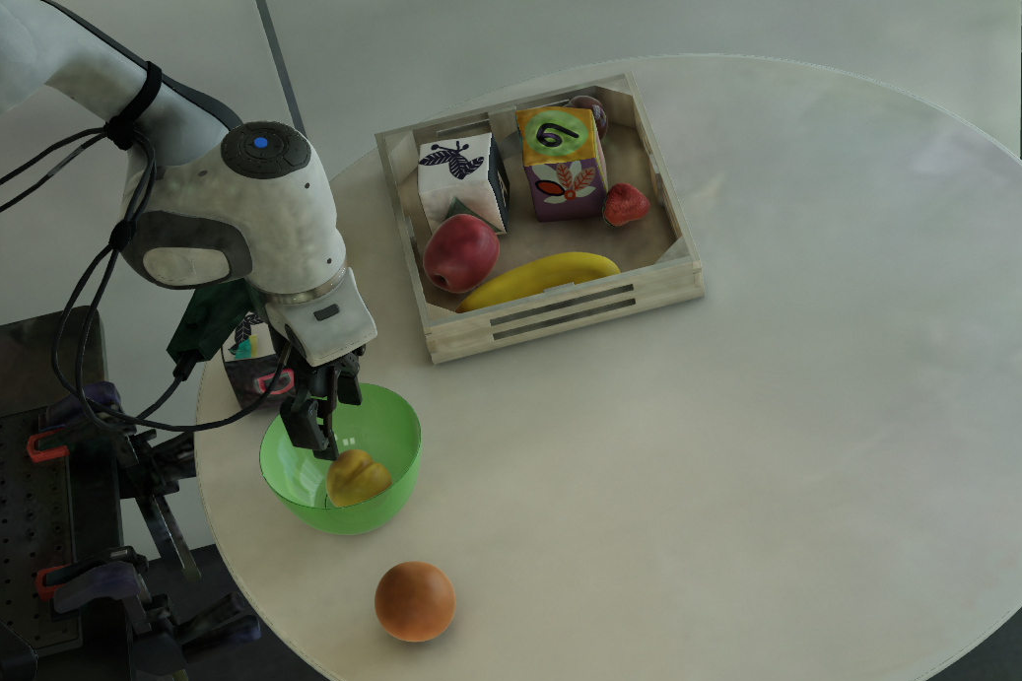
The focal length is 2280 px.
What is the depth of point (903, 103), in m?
2.458
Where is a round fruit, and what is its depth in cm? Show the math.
Location: (408, 612)
Edges: (374, 601), (455, 601)
Apparent size = 455 - 374 = 81 px
Actual size ~ 7.2 cm
Depth = focal length * actual size / apparent size = 2280 * 7.2 / 81 = 202.7 cm
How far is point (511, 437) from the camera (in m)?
2.211
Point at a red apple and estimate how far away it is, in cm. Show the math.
Location: (453, 253)
Edges: (432, 281), (488, 225)
Apparent size = sqrt((488 - 432)**2 + (281 - 225)**2) = 79 px
Actual size ~ 8.1 cm
Depth = focal length * actual size / apparent size = 2280 * 8.1 / 79 = 233.8 cm
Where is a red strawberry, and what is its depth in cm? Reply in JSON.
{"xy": [622, 202], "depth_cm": 234.2}
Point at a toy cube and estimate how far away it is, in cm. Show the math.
Location: (554, 170)
Edges: (553, 106), (574, 219)
Apparent size = sqrt((574 - 553)**2 + (219 - 106)**2) = 115 px
Actual size ~ 11.9 cm
Depth = focal length * actual size / apparent size = 2280 * 11.9 / 115 = 235.9 cm
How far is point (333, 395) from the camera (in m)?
2.025
